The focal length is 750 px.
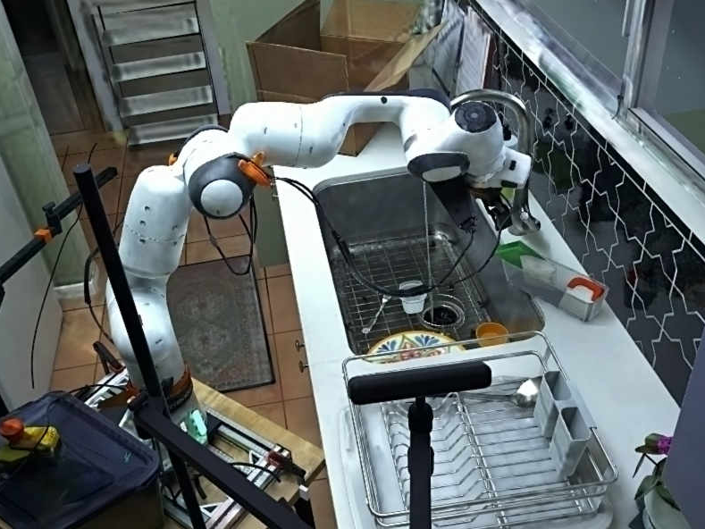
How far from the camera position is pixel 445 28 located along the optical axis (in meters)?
2.382

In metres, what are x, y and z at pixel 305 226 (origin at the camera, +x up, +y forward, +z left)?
(0.097, 1.901, 0.121)

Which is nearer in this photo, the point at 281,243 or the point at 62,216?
the point at 62,216

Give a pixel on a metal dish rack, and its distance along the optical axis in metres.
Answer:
(608,477), 1.159 metres

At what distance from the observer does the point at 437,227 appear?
2216 mm

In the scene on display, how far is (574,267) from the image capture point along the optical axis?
1.706 meters

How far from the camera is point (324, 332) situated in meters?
1.594

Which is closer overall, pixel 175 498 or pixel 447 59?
pixel 175 498

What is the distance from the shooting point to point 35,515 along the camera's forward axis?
4.224 ft

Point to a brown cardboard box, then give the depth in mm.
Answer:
[285, 74], 2065 mm

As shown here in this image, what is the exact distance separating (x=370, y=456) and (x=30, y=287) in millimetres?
1808

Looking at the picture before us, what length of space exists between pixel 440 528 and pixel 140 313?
62.7 cm

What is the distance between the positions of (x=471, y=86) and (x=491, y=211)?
2.638 ft

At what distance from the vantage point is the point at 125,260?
1.313m

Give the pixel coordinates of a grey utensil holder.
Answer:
(561, 409)

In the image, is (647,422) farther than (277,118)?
Yes

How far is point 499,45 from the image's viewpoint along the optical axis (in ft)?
6.527

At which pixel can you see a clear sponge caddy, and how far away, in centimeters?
[563,272], 162.0 centimeters

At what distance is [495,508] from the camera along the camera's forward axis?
1141 millimetres

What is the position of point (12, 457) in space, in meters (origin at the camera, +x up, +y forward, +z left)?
(-0.345, 1.330, 0.608)

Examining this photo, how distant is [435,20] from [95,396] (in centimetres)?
161.1
